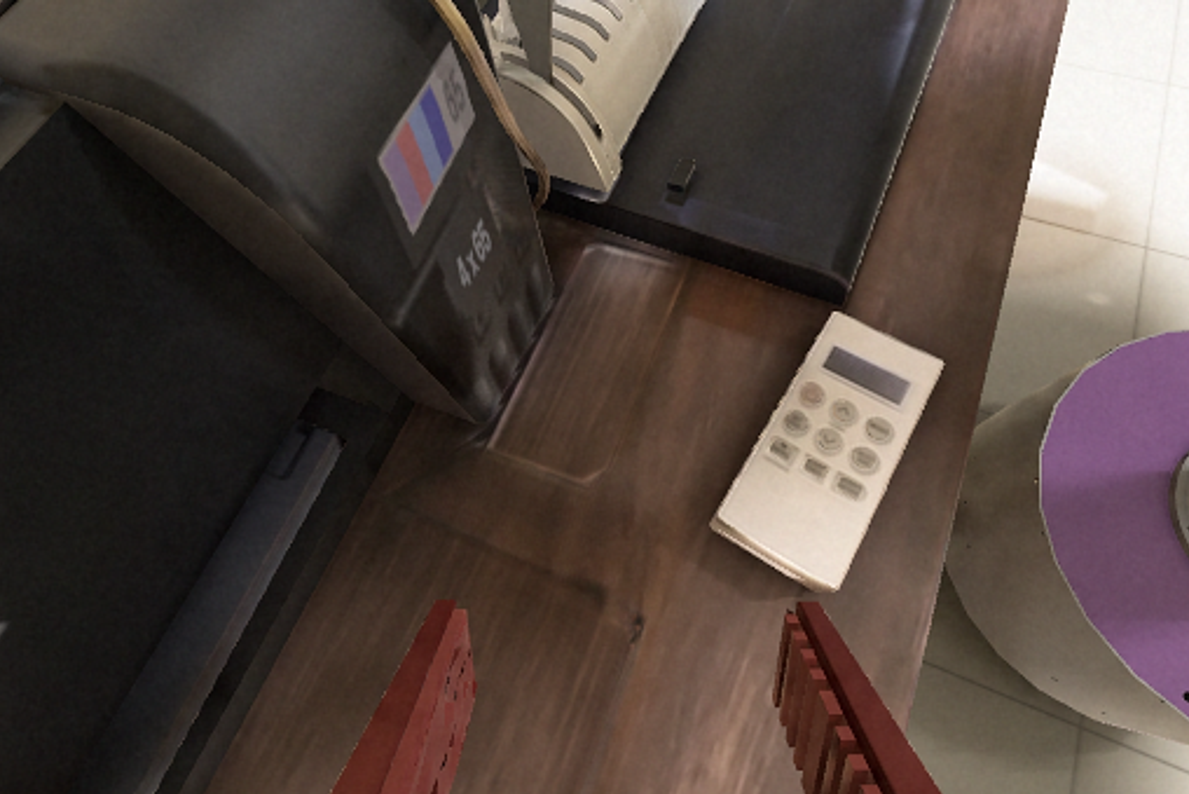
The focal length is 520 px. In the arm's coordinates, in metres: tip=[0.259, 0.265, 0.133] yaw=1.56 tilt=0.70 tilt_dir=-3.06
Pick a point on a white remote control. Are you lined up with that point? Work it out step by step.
White remote control: pixel (841, 411)
Spot straight below the gripper: (639, 623)
Offset right in the image ≈ 0.086 m
Offset up in the image ≈ 0.083 m
Image right, in the arm's axes = (cos(yaw), sin(yaw)) = (cos(1.56), sin(1.56)) = (0.011, 1.000)
Image up, in the arm's axes = (-sin(yaw), cos(yaw)) = (-1.000, 0.011)
Move = offset right × image right + offset up × image up = 0.086 × (0.011, 1.000) + 0.083 × (-1.000, 0.011) = (-0.082, 0.087) m
New position = tip + move = (0.259, 0.265) + (-0.082, 0.087) = (0.177, 0.352) m
Distance to move = √((-0.082)² + 0.087²) = 0.120 m
Lined up (within 0.02 m)? 0.120 ≥ 0.02, so no
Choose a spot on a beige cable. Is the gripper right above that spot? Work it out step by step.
Beige cable: pixel (530, 153)
Spot straight below the gripper: (639, 623)
Offset right in the image ≈ -0.030 m
Offset up in the image ≈ 0.145 m
Image right, in the arm's axes = (cos(yaw), sin(yaw)) = (cos(1.56), sin(1.56)) = (0.011, 1.000)
Image up, in the arm's axes = (-sin(yaw), cos(yaw)) = (-1.000, 0.011)
Move = offset right × image right + offset up × image up = -0.030 × (0.011, 1.000) + 0.145 × (-1.000, 0.011) = (-0.145, -0.028) m
New position = tip + move = (0.259, 0.265) + (-0.145, -0.028) = (0.114, 0.237) m
Distance to move = √((-0.145)² + (-0.028)²) = 0.148 m
Lined up (within 0.02 m)? 0.148 ≥ 0.02, so no
